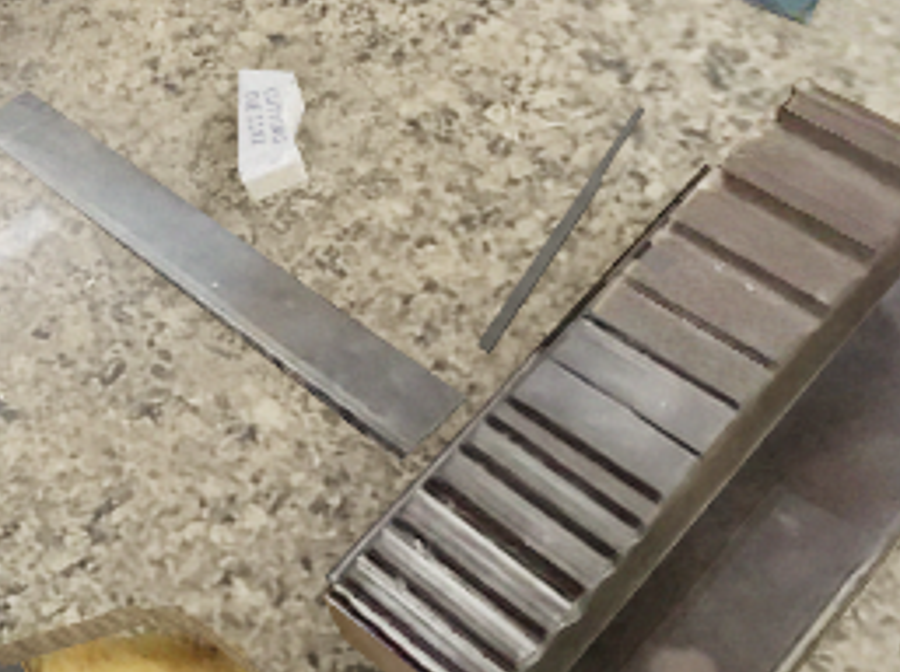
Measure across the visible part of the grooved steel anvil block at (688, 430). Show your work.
True size ≈ 11.3 cm
Edges: (564, 315), (860, 589)
Size in the image = √((860 - 564)² + (589 - 315)²) = 403 px
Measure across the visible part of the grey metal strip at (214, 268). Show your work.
True size ≈ 2.9 cm
Edges: (191, 300), (238, 238)
Size in the image = √((238 - 191)² + (300 - 238)²) = 78 px
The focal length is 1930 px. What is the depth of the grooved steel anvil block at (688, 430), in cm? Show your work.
Depth = focal length · true size / size in the image = 1930 · 11.3 / 403 = 54.1 cm
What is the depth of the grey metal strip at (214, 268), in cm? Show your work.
Depth = focal length · true size / size in the image = 1930 · 2.9 / 78 = 71.8 cm
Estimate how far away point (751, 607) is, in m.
0.546
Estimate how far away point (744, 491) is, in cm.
56.5
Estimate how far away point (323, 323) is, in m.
0.656
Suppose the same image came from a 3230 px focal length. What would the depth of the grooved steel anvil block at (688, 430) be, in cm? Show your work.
Depth = focal length · true size / size in the image = 3230 · 11.3 / 403 = 90.6 cm
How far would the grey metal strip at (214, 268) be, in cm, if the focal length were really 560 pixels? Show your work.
Depth = focal length · true size / size in the image = 560 · 2.9 / 78 = 20.8 cm
